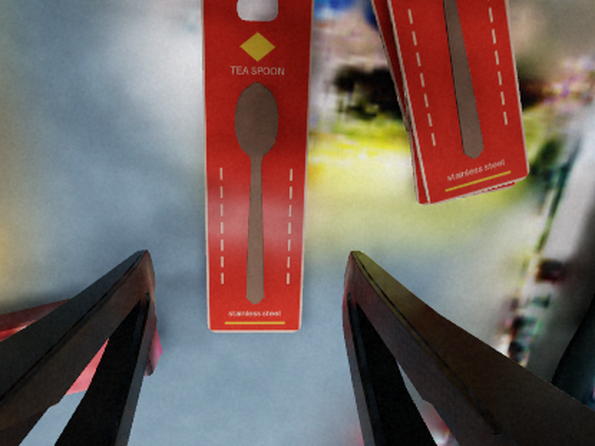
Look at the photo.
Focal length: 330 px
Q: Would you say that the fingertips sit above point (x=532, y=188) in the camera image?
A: no
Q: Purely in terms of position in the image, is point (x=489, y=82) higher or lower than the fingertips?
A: higher
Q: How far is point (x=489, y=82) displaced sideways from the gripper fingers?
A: right by 9.6cm
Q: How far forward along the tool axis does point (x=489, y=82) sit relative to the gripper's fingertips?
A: 5.9cm
